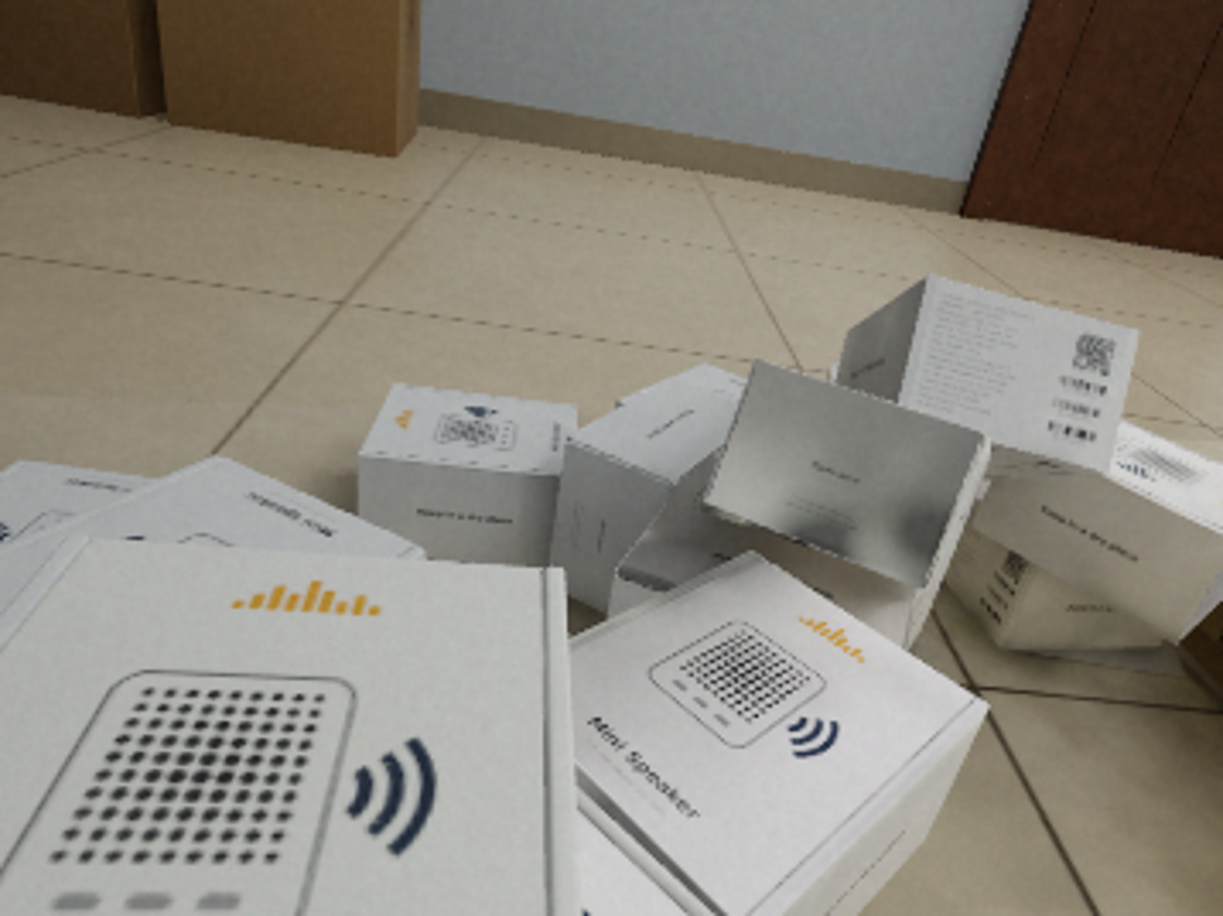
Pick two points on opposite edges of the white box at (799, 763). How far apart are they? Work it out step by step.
Physical size ~ 15.8 cm
Endpoints: (629, 610), (907, 861)
Size in the image = sqrt((907 - 629)**2 + (861 - 610)**2) = 375 px
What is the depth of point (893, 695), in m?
0.343
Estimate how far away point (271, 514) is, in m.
0.381
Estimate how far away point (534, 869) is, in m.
0.156
